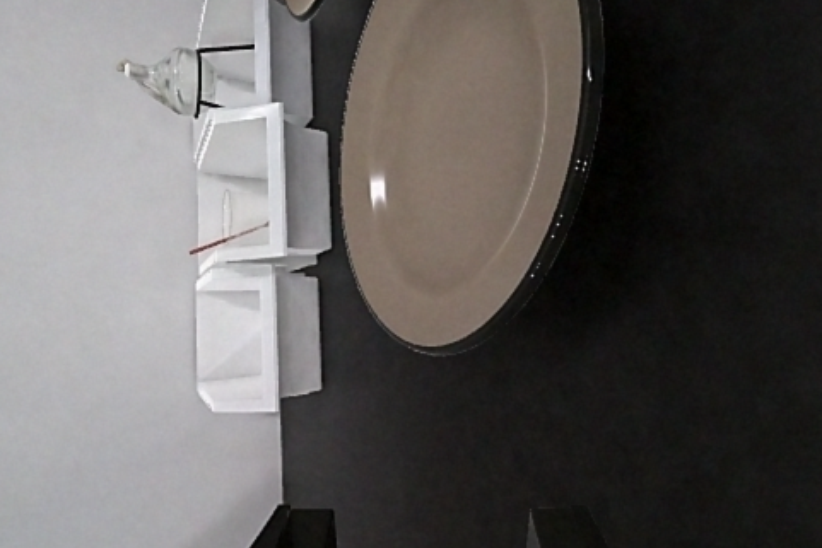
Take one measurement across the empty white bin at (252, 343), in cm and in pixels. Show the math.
Physical span ≈ 15.8 cm
Edge pixels: (258, 265), (258, 411)
Apparent span = 411 − 265 = 146 px
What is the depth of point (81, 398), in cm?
60.3
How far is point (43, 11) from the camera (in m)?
0.622
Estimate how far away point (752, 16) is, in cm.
16.1
